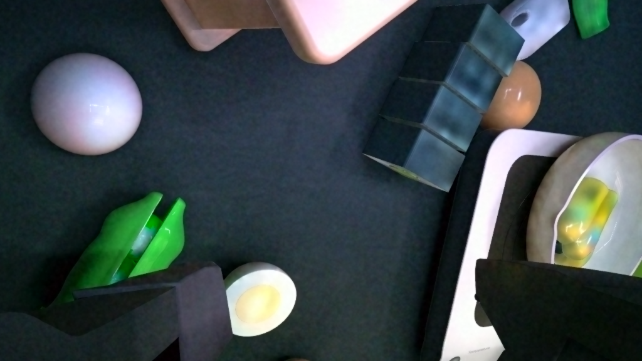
Across and up/down, how far is the white egg at [108, 100] from where the TCP is pointing?
Answer:
Left 8.4 cm, up 4.2 cm
In a straight line, how far is the sushi slice at [397, 143] from the fingertips?
Answer:
15.0 cm
Left or right: which way must the jaws travel to line up with point [66, 222]?
Answer:
Left
in gripper-cam coordinates, is point [353, 127] an up move or a down move?
Answer:
Up
What side-to-side motion aligns the claw with point [317, 165]?
Answer:
Left 1.0 cm
